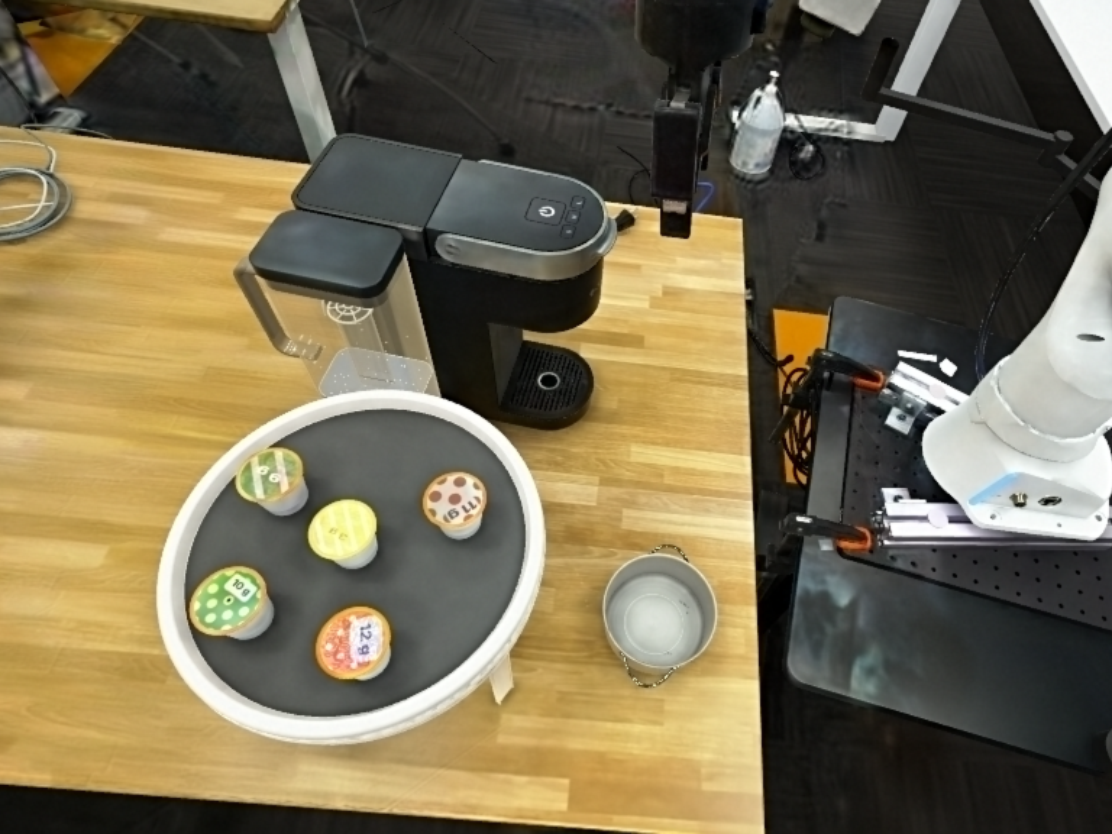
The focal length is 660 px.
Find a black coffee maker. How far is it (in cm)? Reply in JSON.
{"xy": [490, 225], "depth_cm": 62.6}
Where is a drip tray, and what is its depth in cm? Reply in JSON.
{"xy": [552, 381], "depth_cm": 90.8}
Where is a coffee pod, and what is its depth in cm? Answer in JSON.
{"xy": [361, 640], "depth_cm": 47.8}
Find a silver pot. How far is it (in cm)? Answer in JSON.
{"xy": [659, 597], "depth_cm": 75.8}
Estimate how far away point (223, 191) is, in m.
1.049
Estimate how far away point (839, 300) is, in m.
1.040
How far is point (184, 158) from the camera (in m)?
1.082
